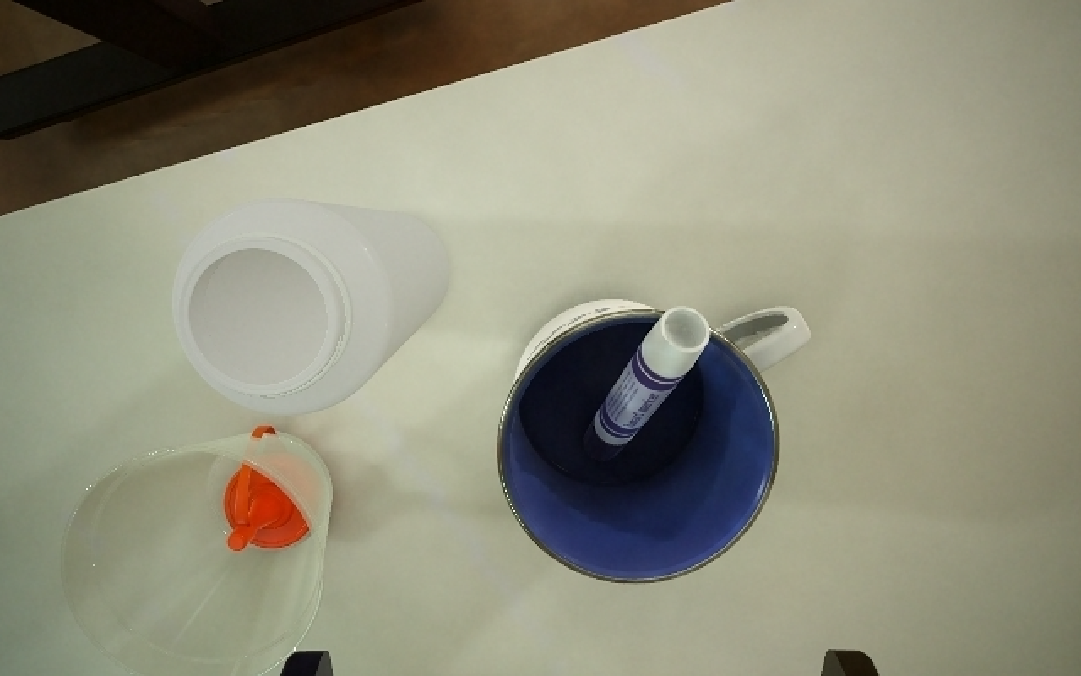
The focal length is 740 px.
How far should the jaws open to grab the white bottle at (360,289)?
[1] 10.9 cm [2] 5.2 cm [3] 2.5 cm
2
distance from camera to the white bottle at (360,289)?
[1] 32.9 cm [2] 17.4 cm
2
